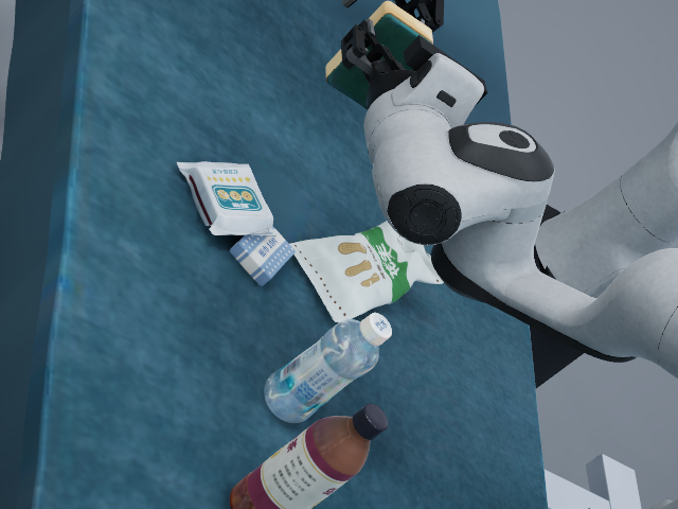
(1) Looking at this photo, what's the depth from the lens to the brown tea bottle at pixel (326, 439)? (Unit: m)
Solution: Approximately 2.15 meters.
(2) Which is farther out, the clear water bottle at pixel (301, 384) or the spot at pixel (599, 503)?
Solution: The spot at pixel (599, 503).
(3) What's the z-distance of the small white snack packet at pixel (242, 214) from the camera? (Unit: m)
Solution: Approximately 2.46 meters.
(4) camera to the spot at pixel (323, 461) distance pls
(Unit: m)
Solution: Approximately 2.15 meters.
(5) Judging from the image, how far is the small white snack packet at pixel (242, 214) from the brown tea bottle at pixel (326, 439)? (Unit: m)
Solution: Approximately 0.39 meters.
